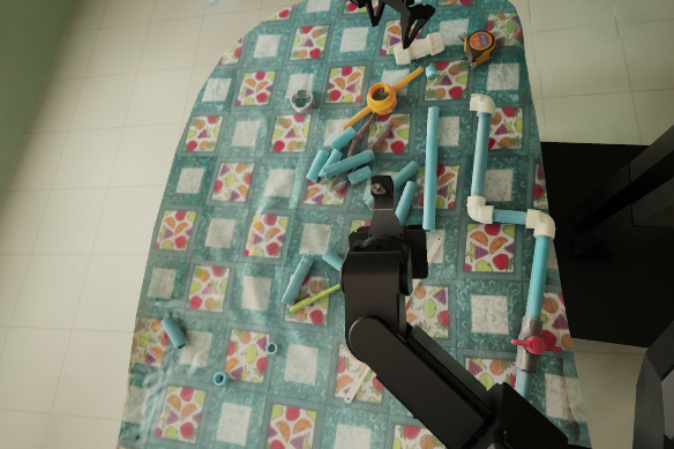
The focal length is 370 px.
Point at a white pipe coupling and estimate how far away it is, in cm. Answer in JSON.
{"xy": [435, 44], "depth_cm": 74.3}
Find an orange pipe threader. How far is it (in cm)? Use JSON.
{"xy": [376, 89], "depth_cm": 74.8}
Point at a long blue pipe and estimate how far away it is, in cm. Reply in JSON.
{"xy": [432, 195], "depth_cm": 66.7}
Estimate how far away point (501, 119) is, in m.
0.708
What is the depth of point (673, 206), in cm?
64.7
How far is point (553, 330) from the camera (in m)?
0.588
